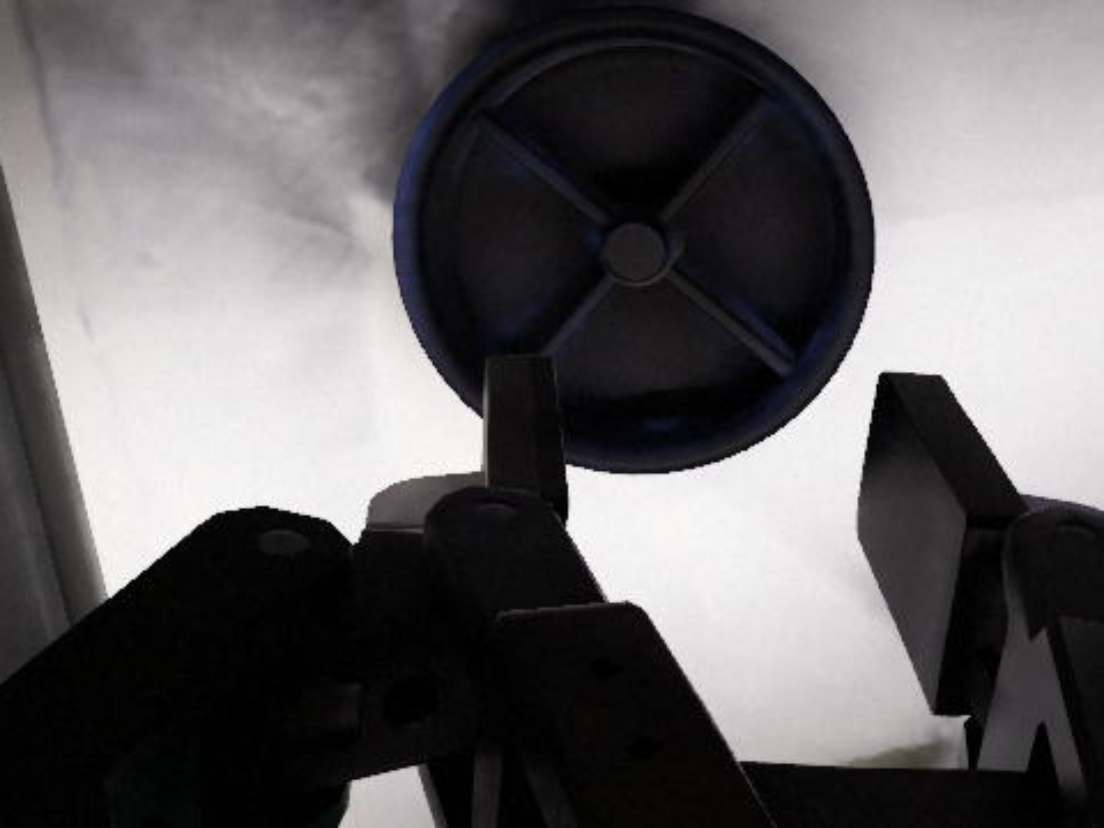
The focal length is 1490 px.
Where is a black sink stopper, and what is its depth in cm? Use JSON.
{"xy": [675, 157], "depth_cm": 26.3}
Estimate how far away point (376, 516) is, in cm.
13.8
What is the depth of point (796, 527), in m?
0.301
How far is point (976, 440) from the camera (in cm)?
15.6
